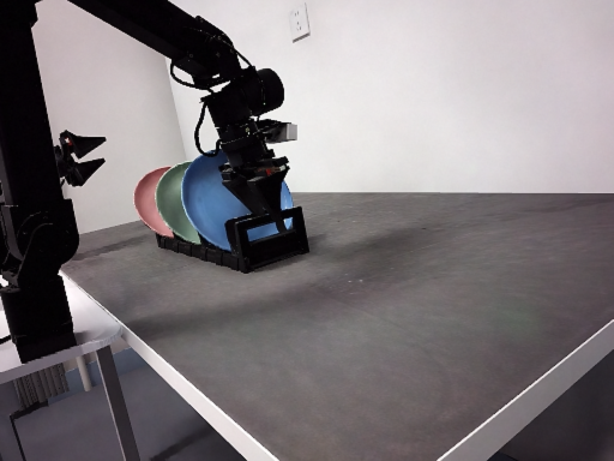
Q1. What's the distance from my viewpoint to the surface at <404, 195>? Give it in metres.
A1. Approximately 1.157 meters.

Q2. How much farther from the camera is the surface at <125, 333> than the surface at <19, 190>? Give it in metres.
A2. Approximately 0.088 meters.

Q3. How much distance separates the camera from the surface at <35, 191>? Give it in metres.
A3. Approximately 0.493 meters.

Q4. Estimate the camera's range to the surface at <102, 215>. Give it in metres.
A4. Approximately 2.088 meters.

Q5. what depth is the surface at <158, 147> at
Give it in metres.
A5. Approximately 2.211 meters.

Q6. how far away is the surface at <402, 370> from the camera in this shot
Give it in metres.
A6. Approximately 0.365 meters.

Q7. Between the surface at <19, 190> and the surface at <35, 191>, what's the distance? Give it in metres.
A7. Approximately 0.014 meters.

